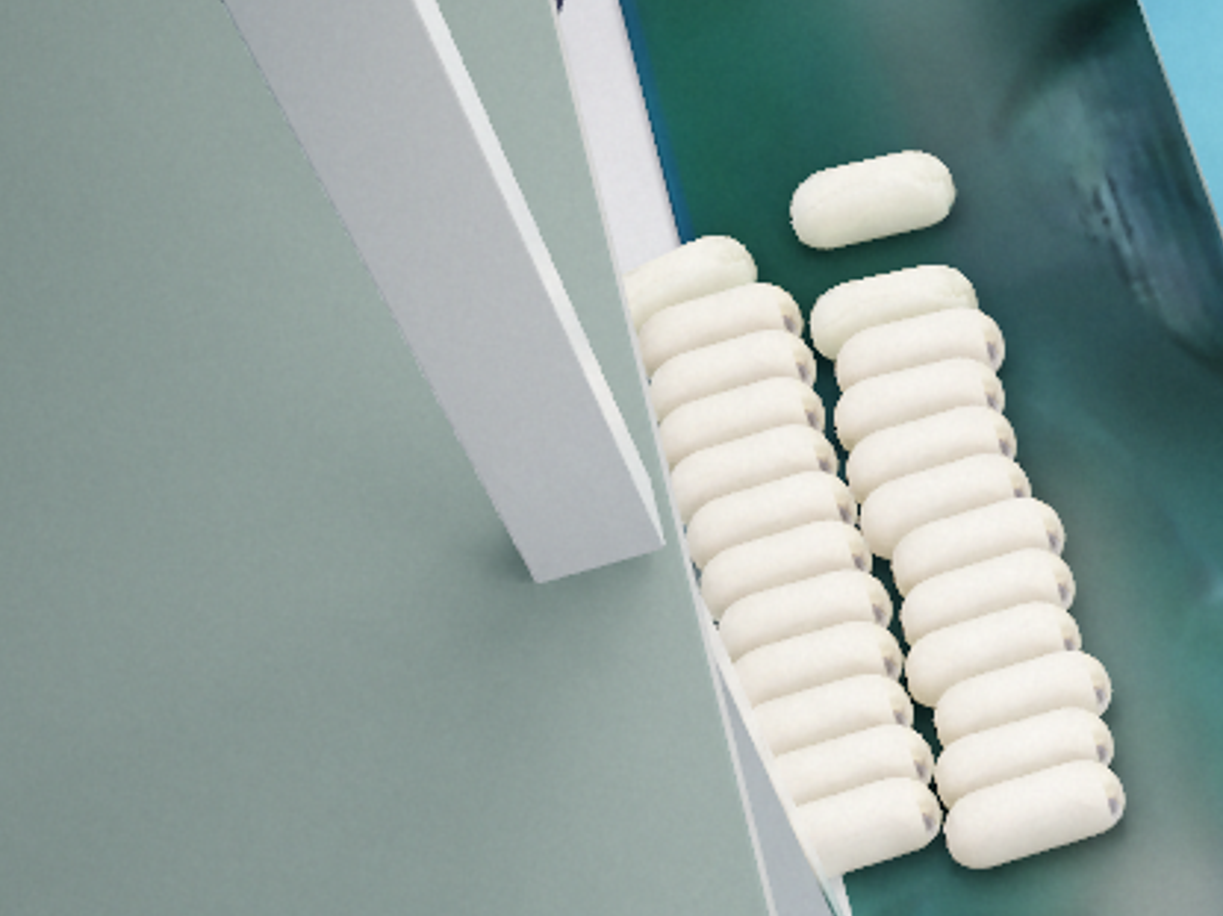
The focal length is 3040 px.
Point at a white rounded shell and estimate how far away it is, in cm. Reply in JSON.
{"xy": [909, 187], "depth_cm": 171.8}
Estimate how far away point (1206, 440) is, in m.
1.668
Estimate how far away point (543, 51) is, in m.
1.256
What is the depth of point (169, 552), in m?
1.177
